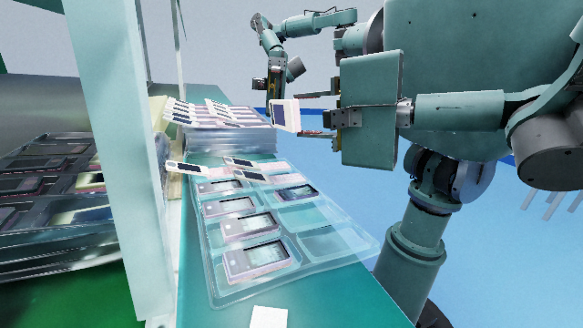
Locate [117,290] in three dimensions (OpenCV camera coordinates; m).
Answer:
(-0.256, 0.186, 0.340)

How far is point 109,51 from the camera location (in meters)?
0.182

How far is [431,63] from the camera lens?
413mm

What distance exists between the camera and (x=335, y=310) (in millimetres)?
329

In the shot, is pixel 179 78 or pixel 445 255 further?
pixel 179 78

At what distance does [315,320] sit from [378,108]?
295 mm

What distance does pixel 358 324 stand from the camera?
31.3 centimetres

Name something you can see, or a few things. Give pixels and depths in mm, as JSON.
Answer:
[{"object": "clear plastic tray", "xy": [317, 247], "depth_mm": 437}, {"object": "flip phone", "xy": [281, 119], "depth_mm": 412}, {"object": "open phone", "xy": [244, 173], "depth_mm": 598}]

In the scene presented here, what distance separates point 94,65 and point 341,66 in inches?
10.23

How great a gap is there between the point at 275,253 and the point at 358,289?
143 millimetres

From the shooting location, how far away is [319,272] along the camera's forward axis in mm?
385

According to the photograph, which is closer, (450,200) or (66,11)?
(66,11)

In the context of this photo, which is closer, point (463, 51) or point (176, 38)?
point (463, 51)

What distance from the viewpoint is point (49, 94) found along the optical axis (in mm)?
1367

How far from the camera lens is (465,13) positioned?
1.109 ft

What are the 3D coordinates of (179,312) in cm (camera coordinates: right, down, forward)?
(-14.7, 19.7, 30.5)

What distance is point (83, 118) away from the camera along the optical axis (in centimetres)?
100.7

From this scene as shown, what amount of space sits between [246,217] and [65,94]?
1.678 meters
